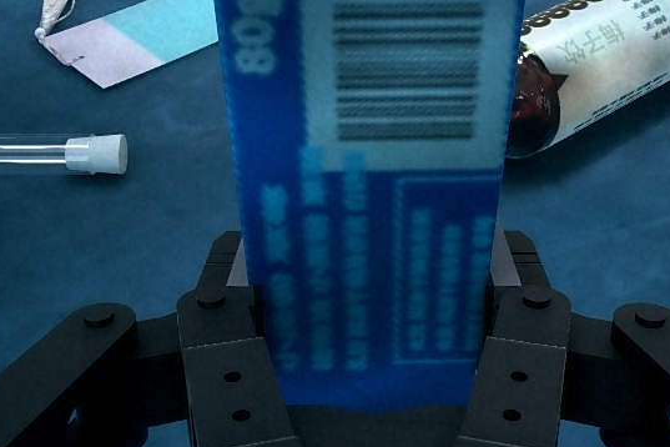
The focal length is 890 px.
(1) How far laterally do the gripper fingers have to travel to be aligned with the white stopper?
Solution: Left 126 millimetres
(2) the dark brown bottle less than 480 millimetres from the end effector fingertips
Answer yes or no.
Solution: Yes
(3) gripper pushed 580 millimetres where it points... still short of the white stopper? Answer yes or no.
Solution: No
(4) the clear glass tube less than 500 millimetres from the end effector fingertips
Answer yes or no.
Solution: Yes
